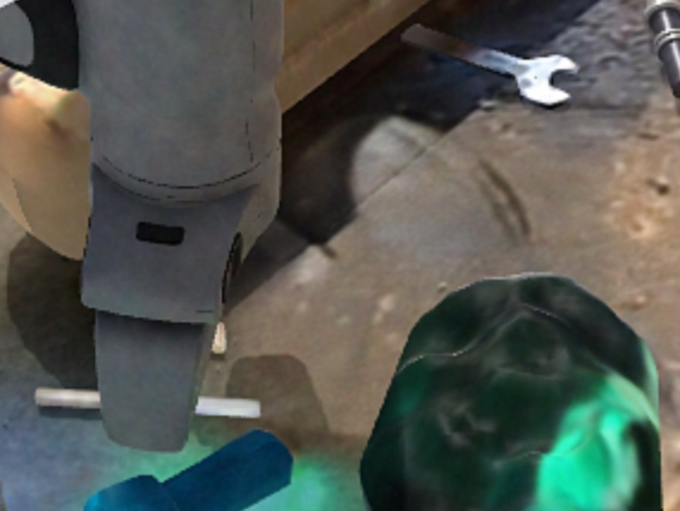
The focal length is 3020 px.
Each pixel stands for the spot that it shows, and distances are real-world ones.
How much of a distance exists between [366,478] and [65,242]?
276mm

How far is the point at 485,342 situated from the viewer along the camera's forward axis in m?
1.380

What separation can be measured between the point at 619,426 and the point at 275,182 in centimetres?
19.4

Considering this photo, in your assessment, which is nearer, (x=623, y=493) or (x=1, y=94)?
(x=623, y=493)

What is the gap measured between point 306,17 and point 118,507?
31.4 cm

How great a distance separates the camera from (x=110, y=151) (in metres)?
1.355

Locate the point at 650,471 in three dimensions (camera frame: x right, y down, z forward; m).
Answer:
(0.137, 0.095, 1.337)

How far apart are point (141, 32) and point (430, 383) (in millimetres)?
217

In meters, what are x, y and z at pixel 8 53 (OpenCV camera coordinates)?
(-0.149, -0.090, 1.355)

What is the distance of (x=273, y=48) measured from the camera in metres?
1.327

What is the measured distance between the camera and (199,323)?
1355mm

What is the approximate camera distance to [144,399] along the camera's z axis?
1367mm

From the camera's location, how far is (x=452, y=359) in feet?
4.532

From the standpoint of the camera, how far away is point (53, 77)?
1348mm

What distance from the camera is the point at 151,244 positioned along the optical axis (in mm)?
1347

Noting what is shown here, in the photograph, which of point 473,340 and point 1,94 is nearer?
point 473,340

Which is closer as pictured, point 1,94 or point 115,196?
point 115,196
